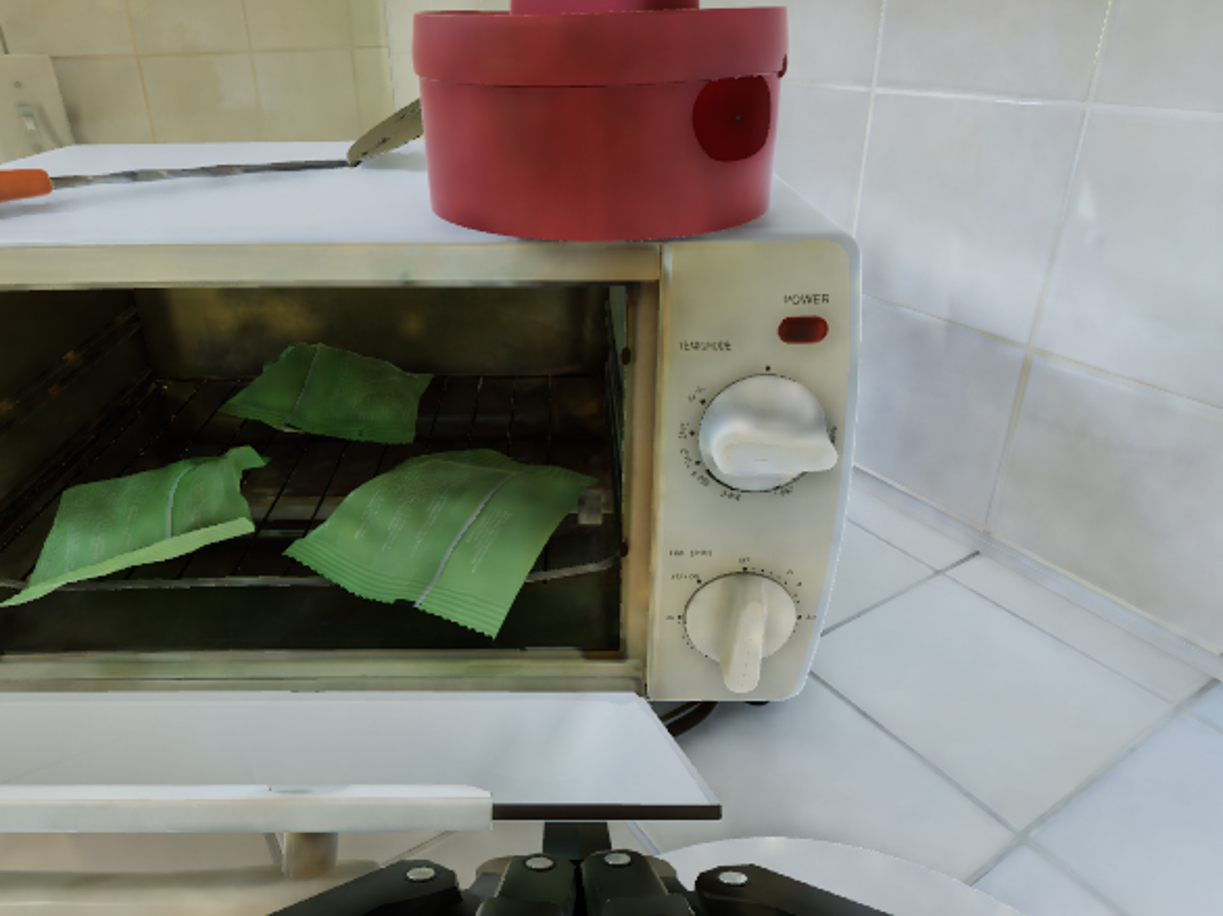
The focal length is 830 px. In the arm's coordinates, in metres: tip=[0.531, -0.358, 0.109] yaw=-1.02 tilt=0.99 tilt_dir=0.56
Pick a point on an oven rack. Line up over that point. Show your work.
Oven rack: at (5, 581)
Going straight down, the gripper lands: below the picture
Error right in the picture ~ -0.211 m
Error up in the picture ~ 0.133 m
Picture right, in the arm's axes = (cos(yaw), sin(yaw)) = (cos(-1.02), sin(-1.02)) = (0.523, -0.852)
Picture up, in the arm's axes = (-sin(yaw), cos(yaw)) = (0.852, 0.523)
Move = error right * picture right + error up * picture up = -0.211 * (0.523, -0.852) + 0.133 * (0.852, 0.523) = (0.003, 0.249) m
Goal = tip + move = (0.531, -0.358) + (0.003, 0.249) = (0.534, -0.109) m
Distance to move = sqrt(0.003**2 + 0.249**2) = 0.249 m
Lined up before moving (within 0.02 m)? 0.249 >= 0.02, so no
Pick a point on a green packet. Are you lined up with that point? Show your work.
Green packet: at (453, 556)
Going straight down, the gripper lands: below the picture
Error right in the picture ~ -0.041 m
Error up in the picture ~ 0.131 m
Picture right, in the arm's axes = (cos(yaw), sin(yaw)) = (cos(-1.02), sin(-1.02)) = (0.523, -0.852)
Picture up, in the arm's axes = (-sin(yaw), cos(yaw)) = (0.852, 0.523)
Move = error right * picture right + error up * picture up = -0.041 * (0.523, -0.852) + 0.131 * (0.852, 0.523) = (0.090, 0.103) m
Goal = tip + move = (0.531, -0.358) + (0.090, 0.103) = (0.621, -0.255) m
Distance to move = sqrt(0.090**2 + 0.103**2) = 0.137 m
Lined up (within 0.02 m)? 0.137 >= 0.02, so no
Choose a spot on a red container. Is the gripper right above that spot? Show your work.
Red container: at (529, 122)
Going straight down, the gripper lands: below the picture
Error right in the picture ~ -0.008 m
Error up in the picture ~ 0.124 m
Picture right, in the arm's axes = (cos(yaw), sin(yaw)) = (cos(-1.02), sin(-1.02)) = (0.523, -0.852)
Picture up, in the arm's axes = (-sin(yaw), cos(yaw)) = (0.852, 0.523)
Move = error right * picture right + error up * picture up = -0.008 * (0.523, -0.852) + 0.124 * (0.852, 0.523) = (0.101, 0.072) m
Goal = tip + move = (0.531, -0.358) + (0.101, 0.072) = (0.632, -0.286) m
Distance to move = sqrt(0.101**2 + 0.072**2) = 0.124 m
Lined up (within 0.02 m)? 0.124 >= 0.02, so no
